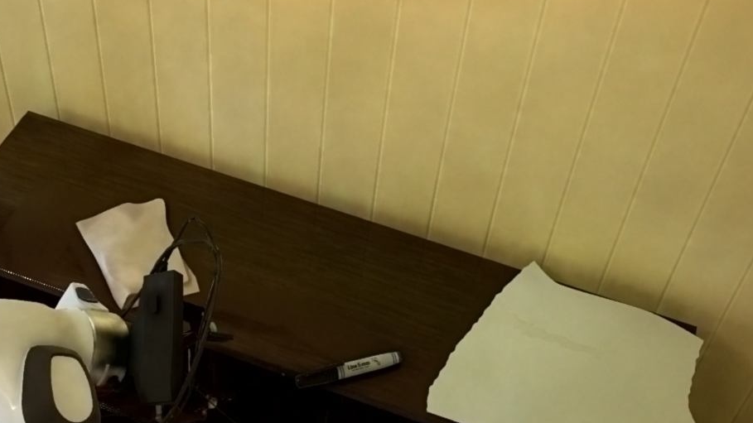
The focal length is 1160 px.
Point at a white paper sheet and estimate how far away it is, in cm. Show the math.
Location: (591, 411)
Opposite edges: (468, 331), (694, 419)
Apparent span = √((694 - 468)² + (419 - 331)²) = 243 px
Actual span ≈ 30.2 cm
Distance = focal length × actual span / apparent span = 1160 × 30.2 / 243 = 144.2 cm
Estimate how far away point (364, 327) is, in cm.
151.2
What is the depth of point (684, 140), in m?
1.376
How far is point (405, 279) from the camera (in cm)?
156.9
